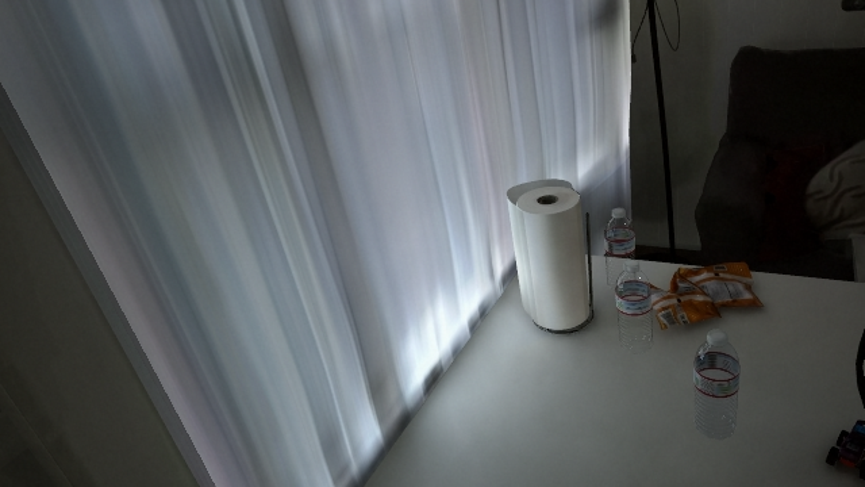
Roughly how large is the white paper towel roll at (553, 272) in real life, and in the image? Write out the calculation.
Real span: about 31.7 cm
Edge pixels: (541, 180), (562, 330)
Span in the image = sqrt((562 - 541)^2 + (330 - 180)^2) = 151 px
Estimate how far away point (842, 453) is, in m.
0.858
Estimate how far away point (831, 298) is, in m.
1.200
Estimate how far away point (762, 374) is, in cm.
106.2
